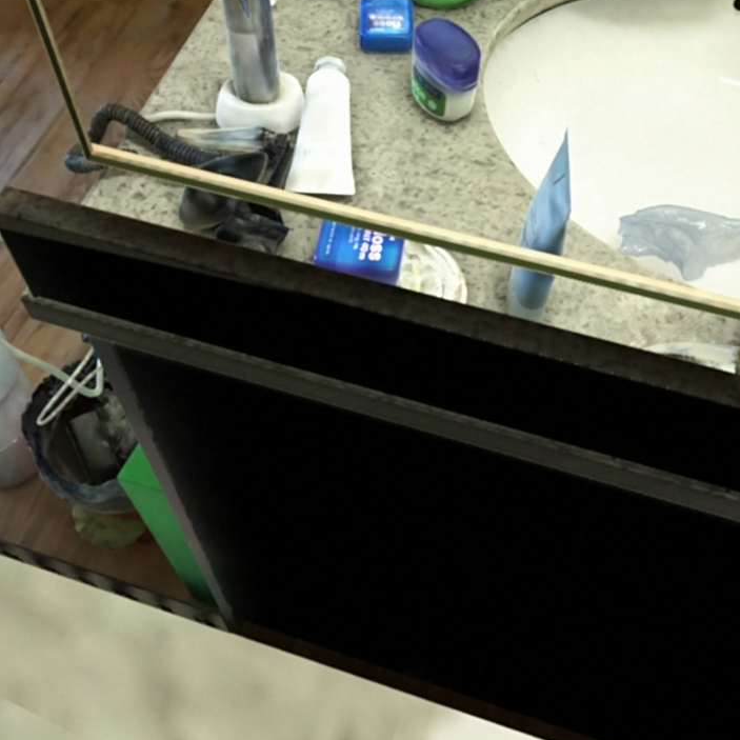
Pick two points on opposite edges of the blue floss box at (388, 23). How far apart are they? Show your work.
Actual size ≈ 4.0 cm
Edge pixels: (360, 23), (413, 23)
Apparent size = 413 - 360 = 53 px
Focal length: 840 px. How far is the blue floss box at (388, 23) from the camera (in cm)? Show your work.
Distance from the camera = focal length * actual size / apparent size = 840 * 4.0 / 53 = 63.4 cm
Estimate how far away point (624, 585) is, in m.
0.593
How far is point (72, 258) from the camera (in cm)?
45.2
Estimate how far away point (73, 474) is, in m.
1.209
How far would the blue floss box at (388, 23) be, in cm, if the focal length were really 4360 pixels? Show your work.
Distance from the camera = focal length * actual size / apparent size = 4360 * 4.0 / 53 = 329.1 cm
